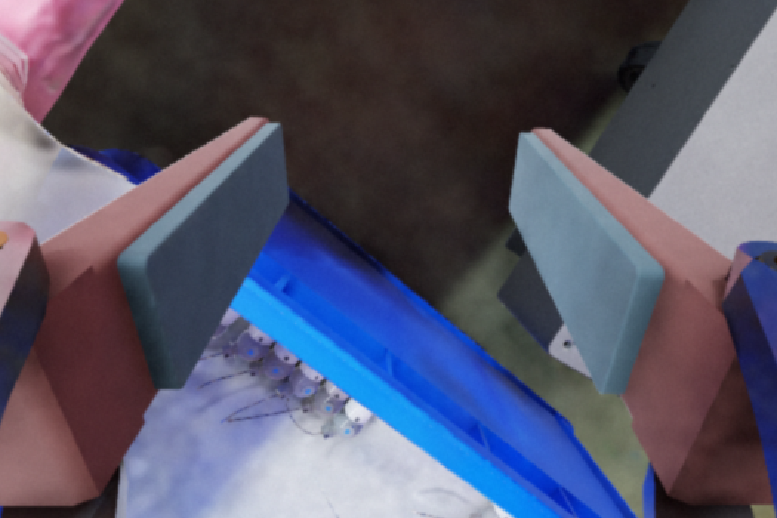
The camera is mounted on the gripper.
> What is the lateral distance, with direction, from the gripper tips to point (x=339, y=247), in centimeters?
7.8 cm left
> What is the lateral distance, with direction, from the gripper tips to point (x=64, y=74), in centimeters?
13.0 cm left
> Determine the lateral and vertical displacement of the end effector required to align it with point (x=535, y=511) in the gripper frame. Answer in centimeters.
7.6 cm right / 23.9 cm down
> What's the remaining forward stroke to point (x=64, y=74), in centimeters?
8.1 cm
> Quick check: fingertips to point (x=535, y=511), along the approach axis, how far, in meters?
0.058 m
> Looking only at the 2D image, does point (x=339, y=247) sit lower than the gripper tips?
yes
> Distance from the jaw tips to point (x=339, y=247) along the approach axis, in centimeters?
34.8 cm
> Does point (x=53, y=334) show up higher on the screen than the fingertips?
no
